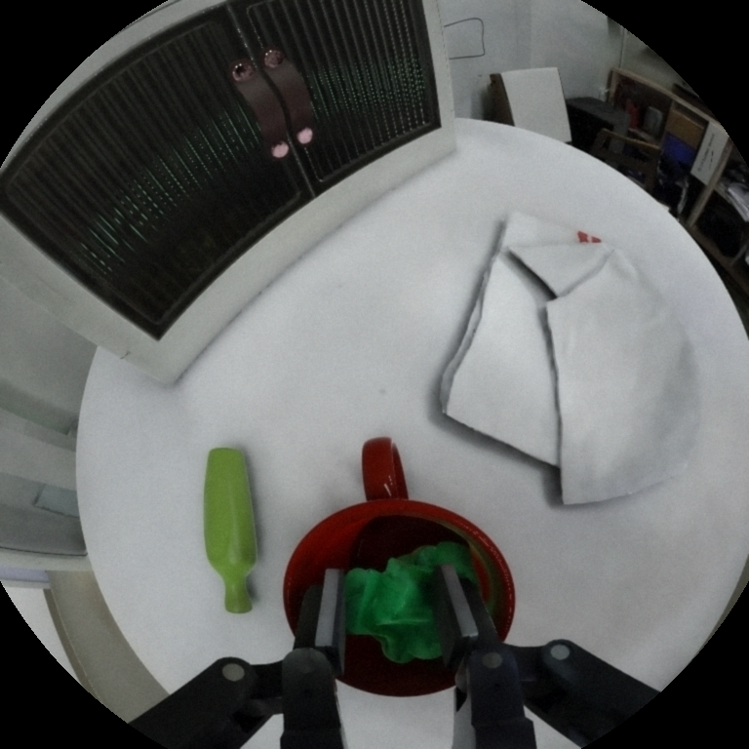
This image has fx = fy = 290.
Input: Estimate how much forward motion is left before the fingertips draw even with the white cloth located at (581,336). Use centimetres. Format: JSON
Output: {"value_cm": 9}
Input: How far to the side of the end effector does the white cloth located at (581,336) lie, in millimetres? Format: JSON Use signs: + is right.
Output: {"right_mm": 138}
